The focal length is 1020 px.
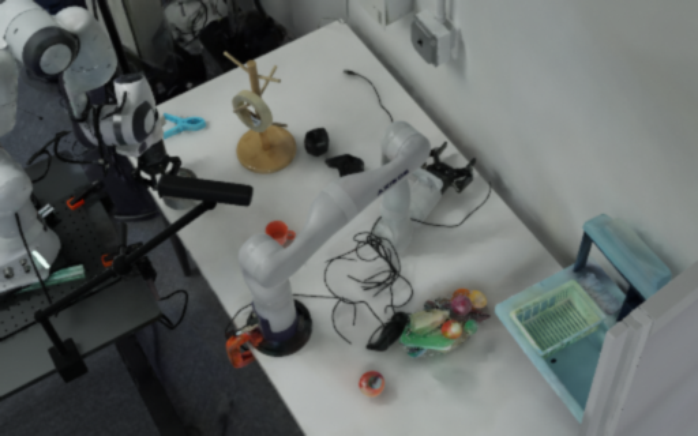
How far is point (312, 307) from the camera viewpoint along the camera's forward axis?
2504mm

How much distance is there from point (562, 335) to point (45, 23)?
132.8cm

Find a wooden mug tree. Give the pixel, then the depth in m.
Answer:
(278,147), 2.771 m

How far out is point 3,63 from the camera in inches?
79.32

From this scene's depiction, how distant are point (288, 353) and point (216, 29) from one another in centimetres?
146.0

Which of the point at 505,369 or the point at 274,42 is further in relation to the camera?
the point at 274,42

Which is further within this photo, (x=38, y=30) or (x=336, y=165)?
(x=336, y=165)

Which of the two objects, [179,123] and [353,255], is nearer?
[353,255]

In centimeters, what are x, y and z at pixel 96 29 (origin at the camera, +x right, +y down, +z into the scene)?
(-52.7, -39.3, 212.3)

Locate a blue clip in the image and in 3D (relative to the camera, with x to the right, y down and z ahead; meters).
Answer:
[188,124], at (-0.443, -0.258, 2.820)

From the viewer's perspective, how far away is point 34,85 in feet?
12.782

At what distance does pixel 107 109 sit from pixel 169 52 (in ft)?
4.516

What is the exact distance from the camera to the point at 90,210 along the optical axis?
2.590m

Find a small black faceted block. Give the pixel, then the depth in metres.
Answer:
(314, 136), 2.743 metres

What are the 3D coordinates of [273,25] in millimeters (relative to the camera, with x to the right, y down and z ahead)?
(-258, -658, 3478)

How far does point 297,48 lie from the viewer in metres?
2.997

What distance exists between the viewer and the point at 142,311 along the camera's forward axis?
2.411 metres

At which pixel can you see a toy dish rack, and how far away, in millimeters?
(577,304), 2400 millimeters

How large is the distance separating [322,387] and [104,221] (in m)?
0.702

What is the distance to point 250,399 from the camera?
316.9 cm

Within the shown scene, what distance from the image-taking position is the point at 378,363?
94.92 inches
